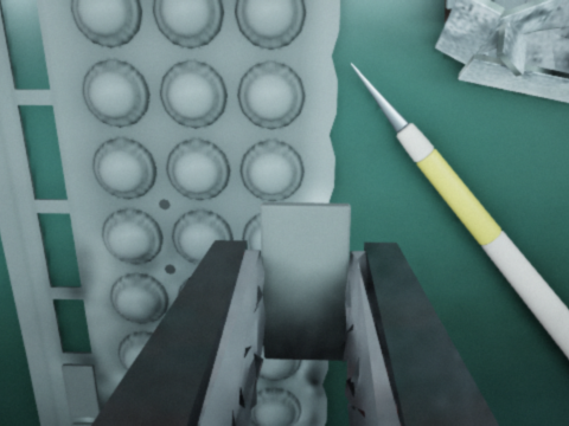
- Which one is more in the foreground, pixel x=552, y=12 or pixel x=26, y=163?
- Pixel x=552, y=12.
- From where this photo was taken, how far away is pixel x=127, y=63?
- About 6 in.
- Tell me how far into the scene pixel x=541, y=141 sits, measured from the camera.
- About 6 in.
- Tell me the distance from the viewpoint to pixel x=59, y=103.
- About 6 in.
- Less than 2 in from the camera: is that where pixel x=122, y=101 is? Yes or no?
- No.
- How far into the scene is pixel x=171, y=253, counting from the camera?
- About 7 in.
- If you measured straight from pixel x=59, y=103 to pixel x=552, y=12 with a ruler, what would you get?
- About 6 in.
